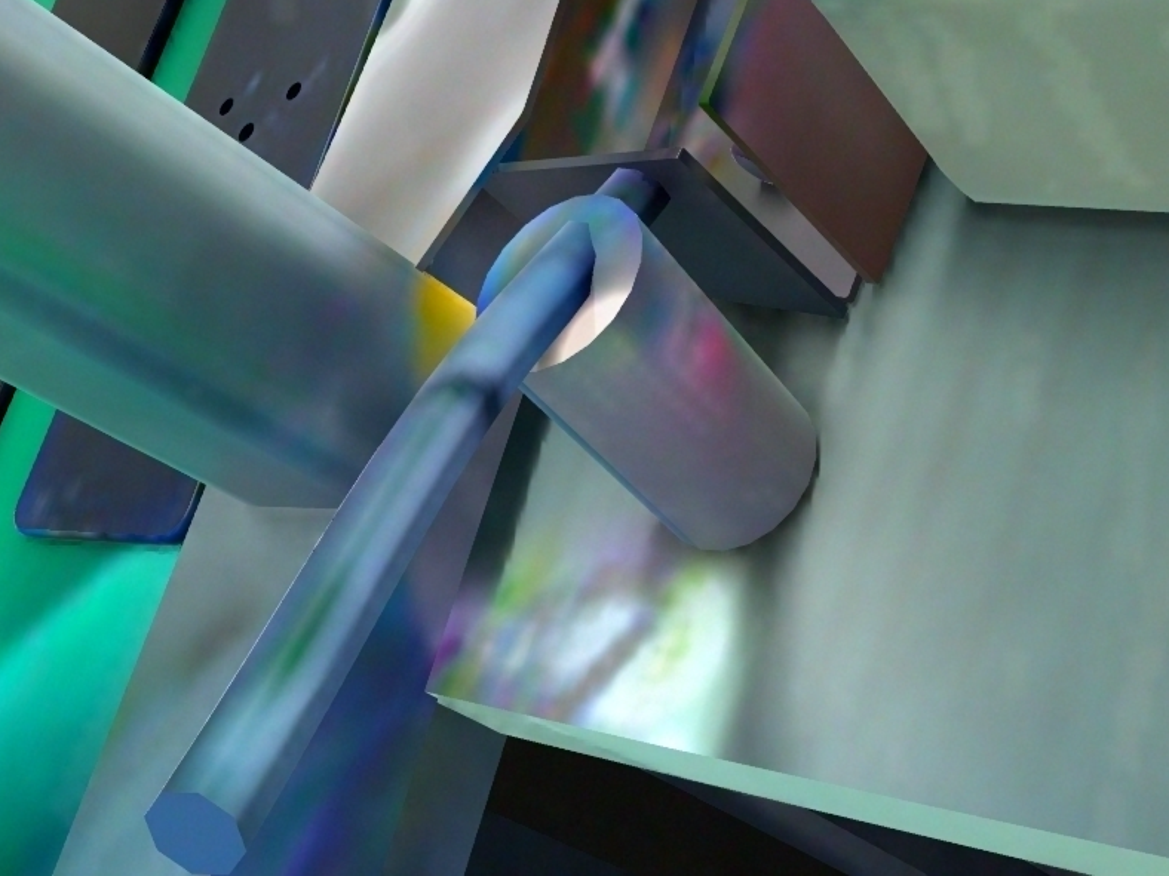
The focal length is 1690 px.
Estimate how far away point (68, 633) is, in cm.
38.1
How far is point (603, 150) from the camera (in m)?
0.341
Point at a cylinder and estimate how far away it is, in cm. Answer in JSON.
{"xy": [727, 421], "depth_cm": 26.7}
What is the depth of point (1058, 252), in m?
0.276
